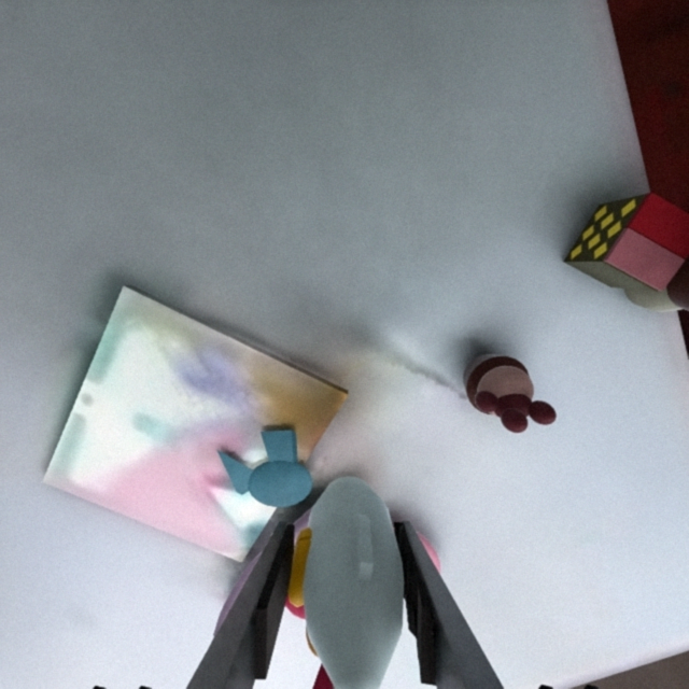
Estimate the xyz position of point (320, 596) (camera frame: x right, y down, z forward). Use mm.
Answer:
(-7, 78, 97)

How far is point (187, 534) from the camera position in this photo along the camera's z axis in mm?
192

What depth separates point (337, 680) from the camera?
0.084 meters

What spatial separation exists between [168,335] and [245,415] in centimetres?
5.8

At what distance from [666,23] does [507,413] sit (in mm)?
1202

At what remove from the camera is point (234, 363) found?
16.4cm

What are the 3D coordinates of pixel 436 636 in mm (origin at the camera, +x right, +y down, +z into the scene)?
(24, 77, 82)

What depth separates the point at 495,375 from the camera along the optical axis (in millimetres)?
146

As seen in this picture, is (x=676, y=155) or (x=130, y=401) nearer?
(x=130, y=401)

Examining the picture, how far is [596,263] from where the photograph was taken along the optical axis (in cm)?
13.7

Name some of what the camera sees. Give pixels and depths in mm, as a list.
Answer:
- flat pastel rectangle (139, 468): 181 mm
- toy fish (286, 474): 176 mm
- pale rounded toy (339, 617): 91 mm
- toy cupcake (508, 399): 141 mm
- diamond-patterned block (637, 261): 131 mm

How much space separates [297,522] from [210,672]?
0.414 feet

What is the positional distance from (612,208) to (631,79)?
3.385 ft

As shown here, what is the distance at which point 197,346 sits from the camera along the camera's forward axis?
16.2 cm

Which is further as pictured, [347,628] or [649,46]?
[649,46]

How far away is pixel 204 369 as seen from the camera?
6.51 inches

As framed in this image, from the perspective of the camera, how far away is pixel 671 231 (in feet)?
0.419

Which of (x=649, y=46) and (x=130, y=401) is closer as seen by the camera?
(x=130, y=401)
